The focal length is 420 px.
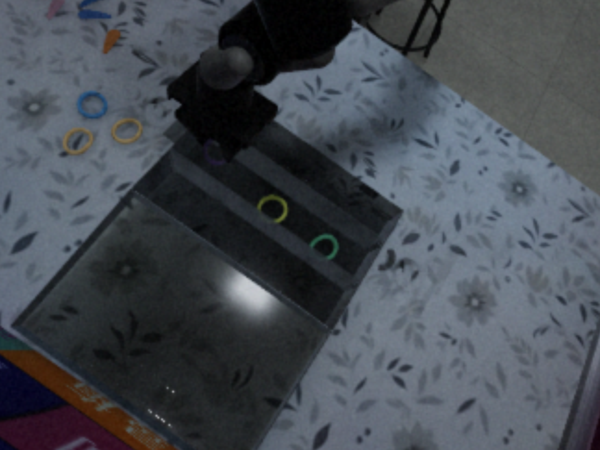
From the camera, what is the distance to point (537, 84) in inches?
73.05

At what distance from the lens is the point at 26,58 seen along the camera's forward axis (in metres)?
0.590

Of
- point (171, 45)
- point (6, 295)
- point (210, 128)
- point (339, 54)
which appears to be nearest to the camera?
point (210, 128)

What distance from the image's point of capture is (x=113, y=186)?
0.555 m

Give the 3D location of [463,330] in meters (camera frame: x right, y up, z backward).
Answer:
(0.234, -0.149, -0.589)

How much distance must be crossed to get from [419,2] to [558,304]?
5.530 ft

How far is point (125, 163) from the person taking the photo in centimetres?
56.8

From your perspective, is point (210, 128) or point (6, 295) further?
point (6, 295)

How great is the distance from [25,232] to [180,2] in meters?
0.424

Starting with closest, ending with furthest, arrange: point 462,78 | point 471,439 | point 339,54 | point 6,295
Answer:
point 6,295
point 471,439
point 339,54
point 462,78

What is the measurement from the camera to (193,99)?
0.434m

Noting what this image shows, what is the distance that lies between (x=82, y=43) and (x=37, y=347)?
1.393 feet

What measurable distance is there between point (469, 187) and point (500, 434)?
35.8 centimetres

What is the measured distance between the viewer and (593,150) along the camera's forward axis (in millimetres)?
1790

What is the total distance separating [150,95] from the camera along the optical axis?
2.000 feet

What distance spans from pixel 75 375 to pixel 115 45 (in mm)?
459

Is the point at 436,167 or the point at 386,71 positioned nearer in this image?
the point at 436,167

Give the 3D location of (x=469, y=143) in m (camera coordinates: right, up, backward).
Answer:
(0.290, 0.139, -0.701)

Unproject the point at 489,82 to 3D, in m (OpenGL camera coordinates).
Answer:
(0.837, 0.627, -1.798)

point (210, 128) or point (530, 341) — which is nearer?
point (210, 128)

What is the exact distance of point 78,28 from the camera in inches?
24.47

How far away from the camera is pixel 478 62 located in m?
1.825

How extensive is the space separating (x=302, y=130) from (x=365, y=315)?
291 mm
